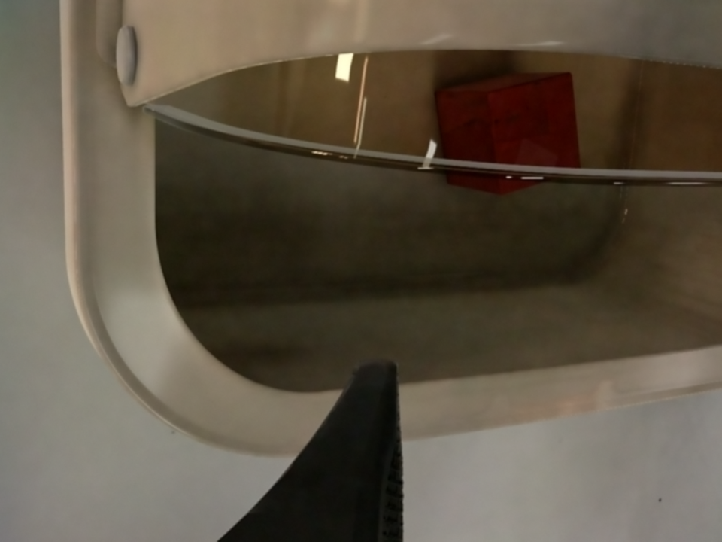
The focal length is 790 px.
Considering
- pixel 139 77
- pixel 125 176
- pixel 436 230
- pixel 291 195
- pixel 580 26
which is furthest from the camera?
pixel 436 230

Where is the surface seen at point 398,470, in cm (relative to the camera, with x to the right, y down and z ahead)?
(0.5, 2.7, 10.7)

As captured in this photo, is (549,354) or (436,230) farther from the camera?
(436,230)

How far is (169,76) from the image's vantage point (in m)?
0.175

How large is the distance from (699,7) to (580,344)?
23.7cm

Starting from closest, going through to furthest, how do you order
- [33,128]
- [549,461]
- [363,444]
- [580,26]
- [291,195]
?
[363,444] → [580,26] → [33,128] → [291,195] → [549,461]

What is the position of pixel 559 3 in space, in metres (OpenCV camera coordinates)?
(0.032, -0.042, 0.126)

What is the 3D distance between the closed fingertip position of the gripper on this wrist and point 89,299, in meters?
0.159

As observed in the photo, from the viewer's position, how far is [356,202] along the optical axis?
399 mm

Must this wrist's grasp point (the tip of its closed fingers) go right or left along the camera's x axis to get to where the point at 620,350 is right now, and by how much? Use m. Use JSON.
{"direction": "right", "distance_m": 0.066}

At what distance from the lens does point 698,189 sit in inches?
16.95

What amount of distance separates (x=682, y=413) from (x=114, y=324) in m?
0.442

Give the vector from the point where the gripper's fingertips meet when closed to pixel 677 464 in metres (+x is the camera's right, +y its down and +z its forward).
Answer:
(0.173, 0.116, 0.432)

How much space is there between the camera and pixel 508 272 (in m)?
0.450

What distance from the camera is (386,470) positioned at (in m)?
0.093

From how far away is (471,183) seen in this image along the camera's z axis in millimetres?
397

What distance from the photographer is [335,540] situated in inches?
2.98

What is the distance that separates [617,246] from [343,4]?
0.377m

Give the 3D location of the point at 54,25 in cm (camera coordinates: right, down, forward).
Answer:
(-12.5, -10.0, 32.7)

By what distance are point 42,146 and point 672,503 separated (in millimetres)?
474

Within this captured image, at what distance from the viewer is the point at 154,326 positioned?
0.231m

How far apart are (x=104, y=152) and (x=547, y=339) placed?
0.720 feet

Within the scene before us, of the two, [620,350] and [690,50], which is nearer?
[690,50]

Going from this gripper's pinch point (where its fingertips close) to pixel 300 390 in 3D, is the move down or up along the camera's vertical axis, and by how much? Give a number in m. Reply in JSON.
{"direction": "down", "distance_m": 0.022}

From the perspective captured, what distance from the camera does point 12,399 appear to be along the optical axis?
0.350m

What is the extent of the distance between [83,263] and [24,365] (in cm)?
15.5
